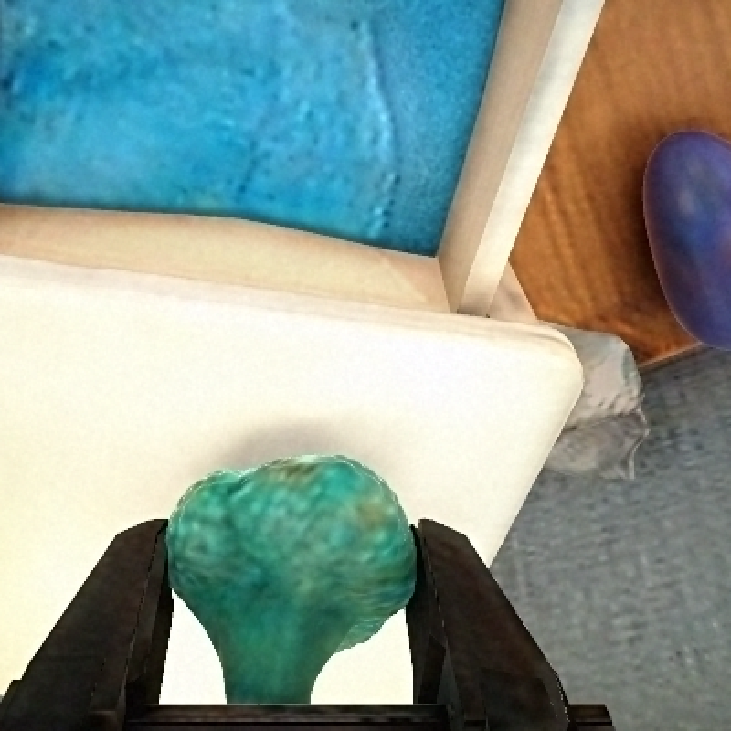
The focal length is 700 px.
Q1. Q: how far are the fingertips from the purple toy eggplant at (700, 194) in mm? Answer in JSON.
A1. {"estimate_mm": 148}

